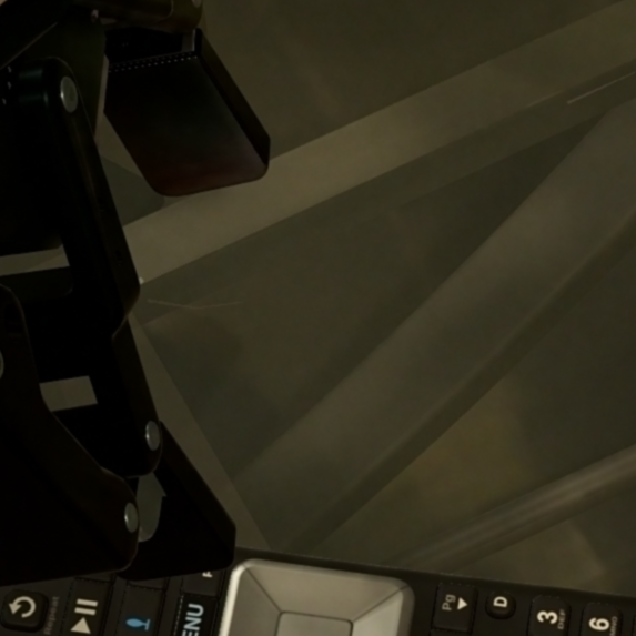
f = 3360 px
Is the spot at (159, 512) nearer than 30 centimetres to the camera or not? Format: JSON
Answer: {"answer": false}
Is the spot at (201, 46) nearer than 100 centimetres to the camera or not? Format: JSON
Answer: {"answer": true}
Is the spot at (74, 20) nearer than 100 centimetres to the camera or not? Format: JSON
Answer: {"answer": true}
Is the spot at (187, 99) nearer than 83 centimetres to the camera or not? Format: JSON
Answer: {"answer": true}
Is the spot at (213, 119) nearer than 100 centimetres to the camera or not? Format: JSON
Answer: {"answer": true}
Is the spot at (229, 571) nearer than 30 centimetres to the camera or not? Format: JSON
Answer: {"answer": false}
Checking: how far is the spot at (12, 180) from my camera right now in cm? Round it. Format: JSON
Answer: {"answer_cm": 49}
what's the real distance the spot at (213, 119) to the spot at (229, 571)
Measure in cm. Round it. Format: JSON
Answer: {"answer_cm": 9}
